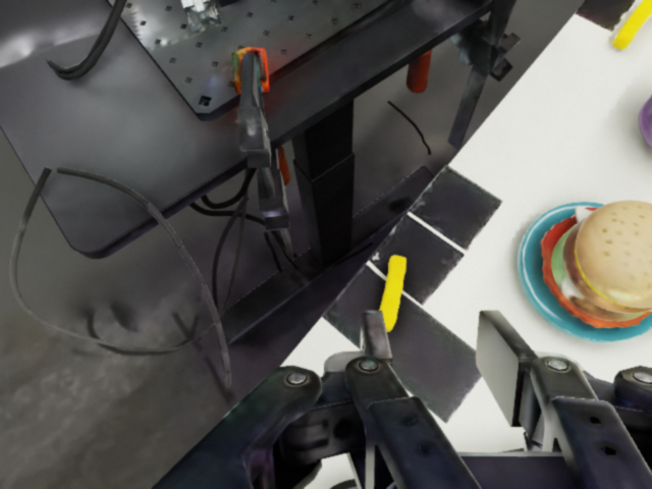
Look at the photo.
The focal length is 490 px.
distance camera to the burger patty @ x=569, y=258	0.297 metres
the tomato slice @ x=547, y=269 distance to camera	0.316 metres
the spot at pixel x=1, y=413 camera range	1.095 metres
